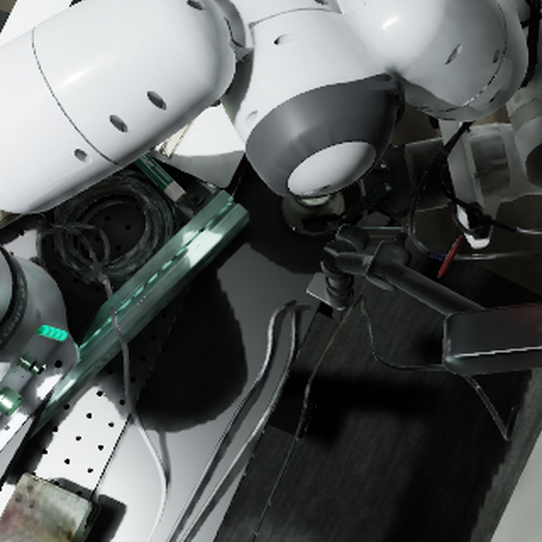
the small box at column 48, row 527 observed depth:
1.1 m
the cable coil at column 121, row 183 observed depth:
1.2 m
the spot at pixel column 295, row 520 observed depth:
2.1 m
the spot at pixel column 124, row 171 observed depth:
1.2 m
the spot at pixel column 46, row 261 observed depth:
1.2 m
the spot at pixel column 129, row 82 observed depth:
0.7 m
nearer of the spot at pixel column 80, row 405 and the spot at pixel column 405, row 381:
the spot at pixel column 80, row 405
